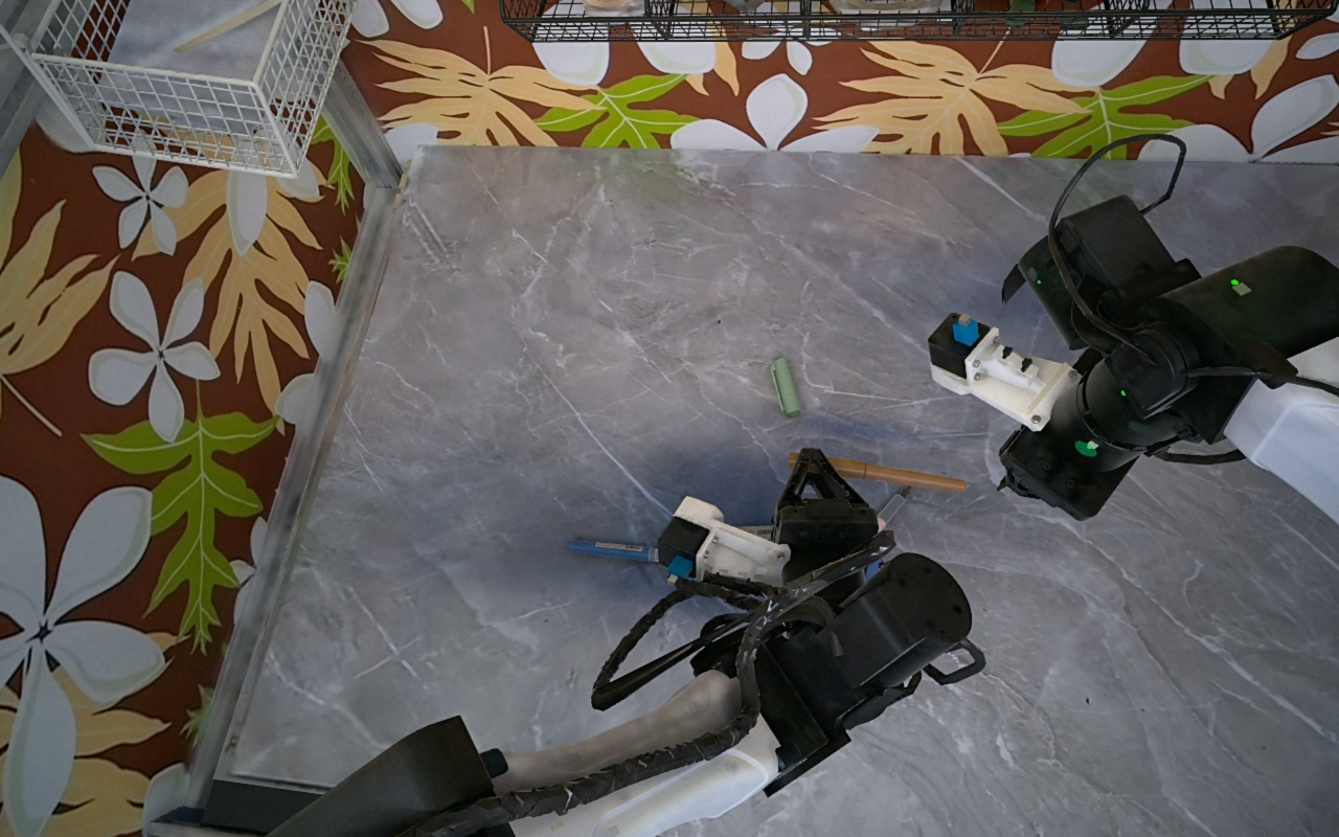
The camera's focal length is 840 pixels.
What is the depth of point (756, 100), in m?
0.887
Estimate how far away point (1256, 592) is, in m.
0.695
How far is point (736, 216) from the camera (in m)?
0.908
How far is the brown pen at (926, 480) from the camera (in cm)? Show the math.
Actual size ≈ 7.6 cm
Edge pixels: (866, 471), (966, 487)
Apparent size = √((966 − 866)² + (487 − 471)²) = 101 px
Depth = focal length × actual size ÷ apparent size = 840 × 7.6 ÷ 101 = 63.2 cm
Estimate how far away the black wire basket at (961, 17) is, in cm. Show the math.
Actual size ≈ 56.2 cm
Edge pixels: (502, 21), (1319, 21)
Apparent size = 1319 − 502 = 817 px
Depth = focal length × actual size ÷ apparent size = 840 × 56.2 ÷ 817 = 57.8 cm
